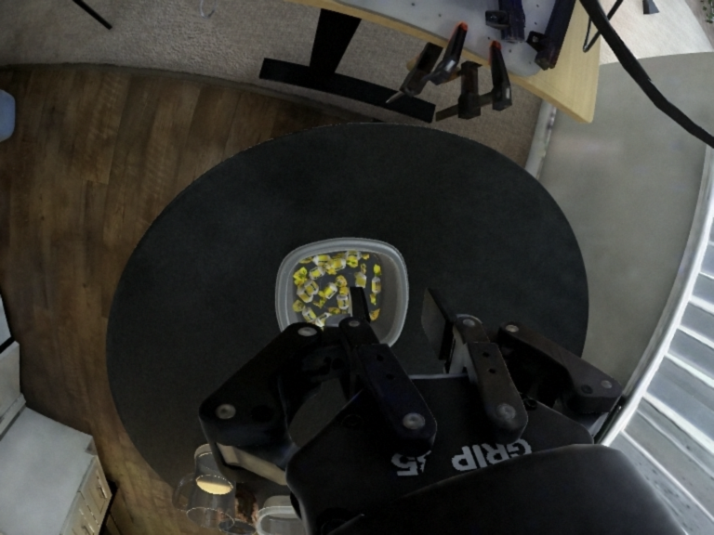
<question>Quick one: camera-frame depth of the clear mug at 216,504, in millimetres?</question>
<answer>400</answer>
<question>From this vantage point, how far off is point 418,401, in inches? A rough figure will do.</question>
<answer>3</answer>
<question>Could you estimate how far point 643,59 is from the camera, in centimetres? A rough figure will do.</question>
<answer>66</answer>
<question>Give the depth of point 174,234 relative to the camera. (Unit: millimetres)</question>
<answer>401</answer>
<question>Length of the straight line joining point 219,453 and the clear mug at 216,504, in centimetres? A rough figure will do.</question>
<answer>51</answer>
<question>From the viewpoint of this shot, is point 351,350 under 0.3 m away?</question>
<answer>Yes</answer>
